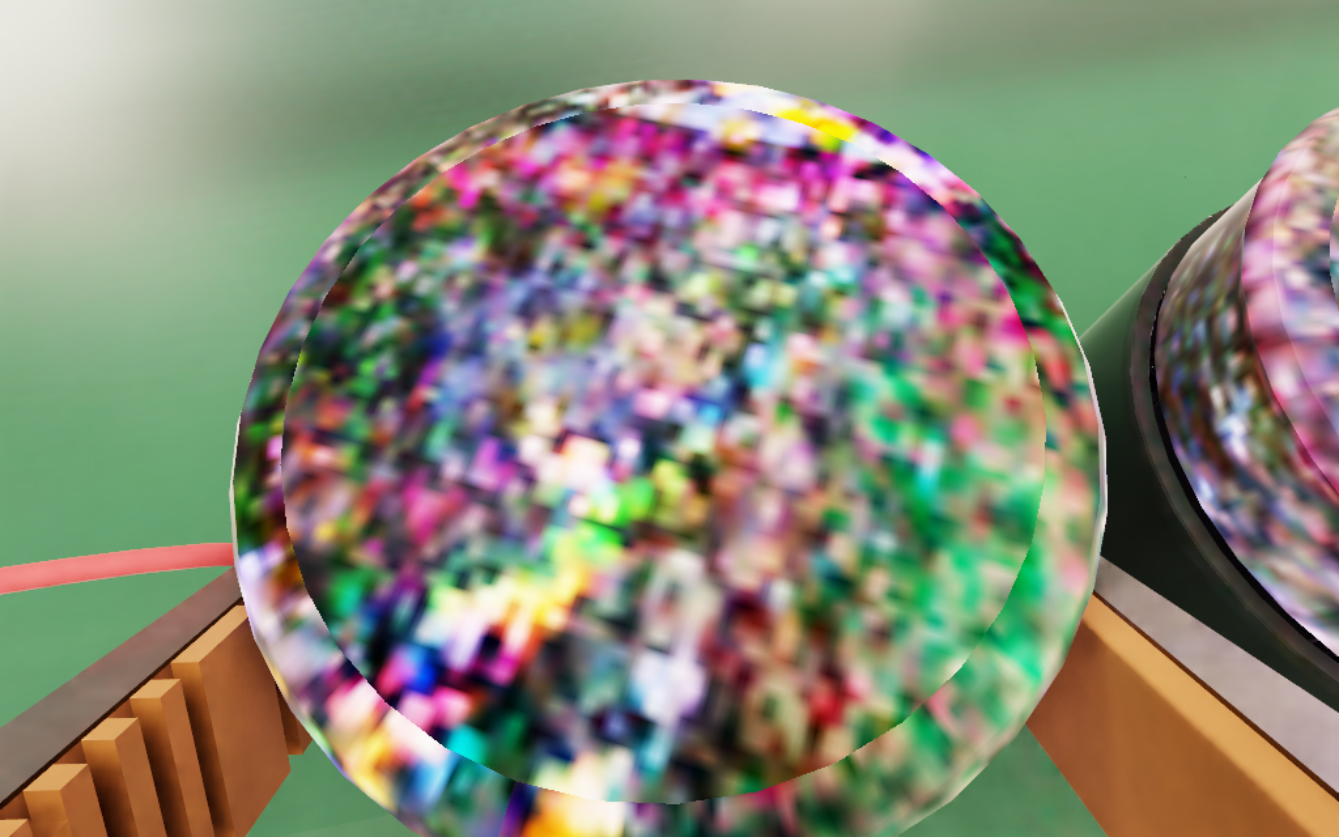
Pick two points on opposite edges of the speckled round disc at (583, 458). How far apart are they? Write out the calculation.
Real size: about 7.1 cm
Endpoints: (232, 458), (1105, 458)
Size in the image = 1105 - 232 = 873 px
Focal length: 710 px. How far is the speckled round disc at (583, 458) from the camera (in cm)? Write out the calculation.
Depth = focal length * real size / size in the image = 710 * 7.1 / 873 = 5.8 cm
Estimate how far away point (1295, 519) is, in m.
0.069
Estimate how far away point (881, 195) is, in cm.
6.7
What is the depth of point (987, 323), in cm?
6.1
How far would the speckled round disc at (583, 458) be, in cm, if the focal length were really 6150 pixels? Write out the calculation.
Depth = focal length * real size / size in the image = 6150 * 7.1 / 873 = 50.0 cm
